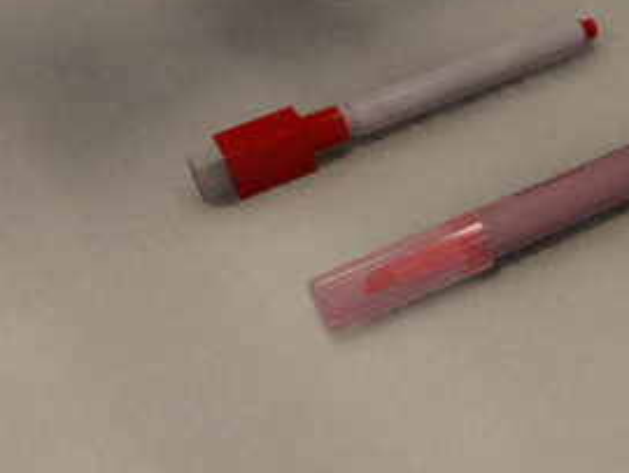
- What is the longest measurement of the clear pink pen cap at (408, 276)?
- 40 mm.
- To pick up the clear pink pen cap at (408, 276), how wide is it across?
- 13 mm.
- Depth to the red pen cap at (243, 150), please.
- 251 mm.
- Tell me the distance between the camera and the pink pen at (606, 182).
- 234 mm.
